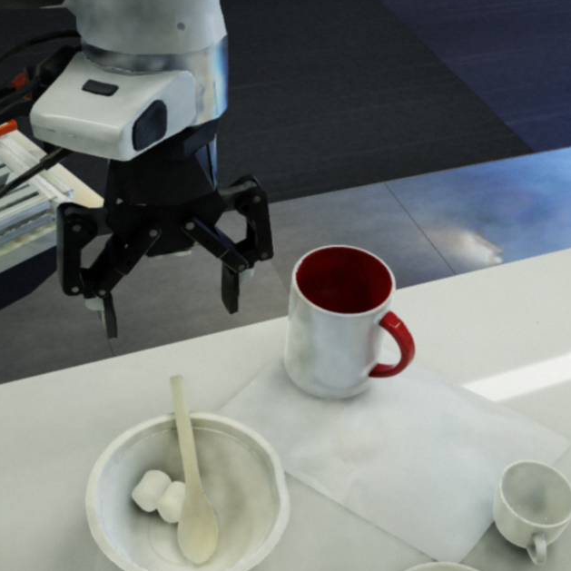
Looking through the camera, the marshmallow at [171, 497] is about 26.4 in away.
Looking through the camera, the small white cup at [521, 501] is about 28.1 in away.
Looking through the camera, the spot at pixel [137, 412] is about 29.8 in away.
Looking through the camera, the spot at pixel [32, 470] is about 27.8 in away.
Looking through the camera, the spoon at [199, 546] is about 26.2 in away.
